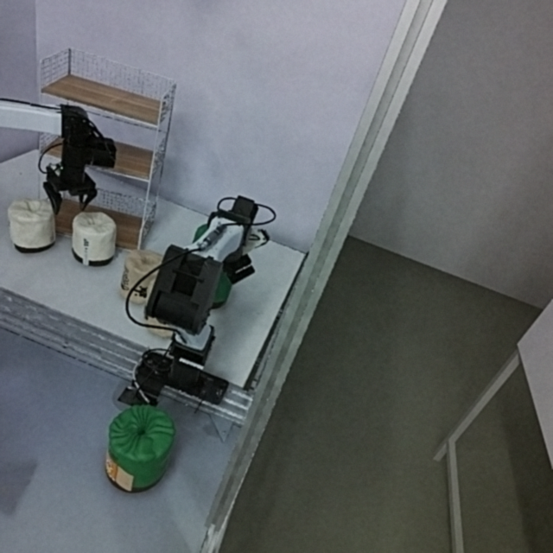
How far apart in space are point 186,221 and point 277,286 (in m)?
0.430

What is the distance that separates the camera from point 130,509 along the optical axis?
832 millimetres

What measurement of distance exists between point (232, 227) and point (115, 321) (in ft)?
1.589

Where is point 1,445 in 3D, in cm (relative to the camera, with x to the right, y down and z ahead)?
(-50.7, 31.1, 85.9)

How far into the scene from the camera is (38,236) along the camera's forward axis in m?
1.272

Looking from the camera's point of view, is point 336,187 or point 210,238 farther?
point 210,238

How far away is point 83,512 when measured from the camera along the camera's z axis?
0.806 meters

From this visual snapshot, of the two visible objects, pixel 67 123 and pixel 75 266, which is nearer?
pixel 67 123

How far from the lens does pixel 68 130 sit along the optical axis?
1073mm

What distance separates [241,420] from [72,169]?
2.385ft

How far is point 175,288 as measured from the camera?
749 millimetres

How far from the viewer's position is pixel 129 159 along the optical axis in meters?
1.359

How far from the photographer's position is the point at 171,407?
1.025 meters

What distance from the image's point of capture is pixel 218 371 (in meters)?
1.142

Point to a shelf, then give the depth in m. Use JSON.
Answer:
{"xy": [100, 98], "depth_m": 1.235}

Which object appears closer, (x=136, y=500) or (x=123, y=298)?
(x=136, y=500)

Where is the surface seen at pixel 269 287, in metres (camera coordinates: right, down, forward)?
(-0.023, 0.034, 1.481)

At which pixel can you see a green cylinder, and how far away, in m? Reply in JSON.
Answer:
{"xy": [146, 447], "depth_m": 0.807}

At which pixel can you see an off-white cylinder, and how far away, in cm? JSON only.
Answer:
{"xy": [100, 247], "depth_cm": 128.7}

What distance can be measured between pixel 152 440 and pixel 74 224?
2.303 ft
